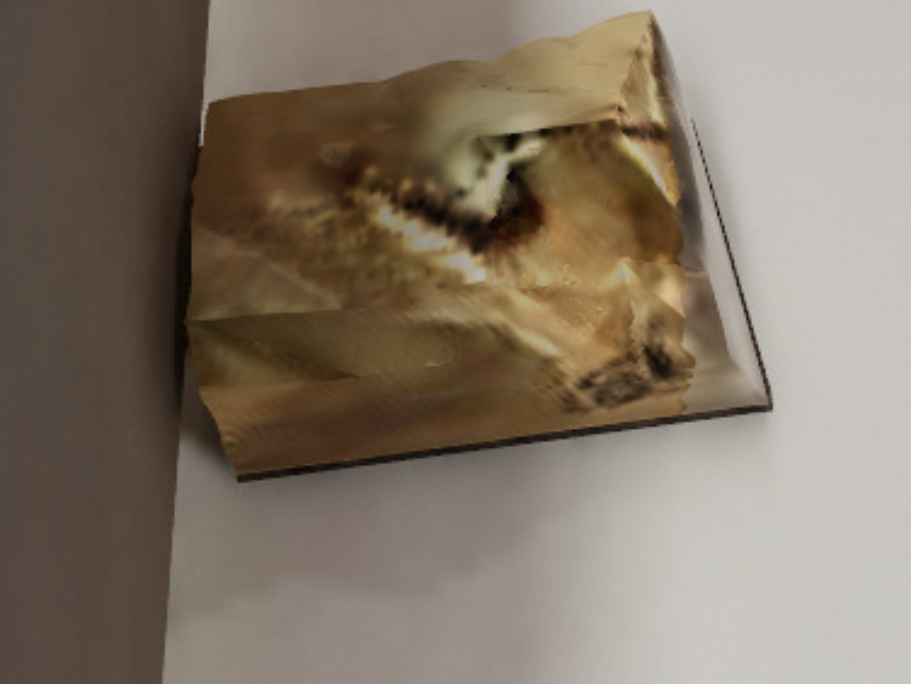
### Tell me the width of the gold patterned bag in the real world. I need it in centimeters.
13.8

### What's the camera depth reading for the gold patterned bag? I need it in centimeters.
41.2

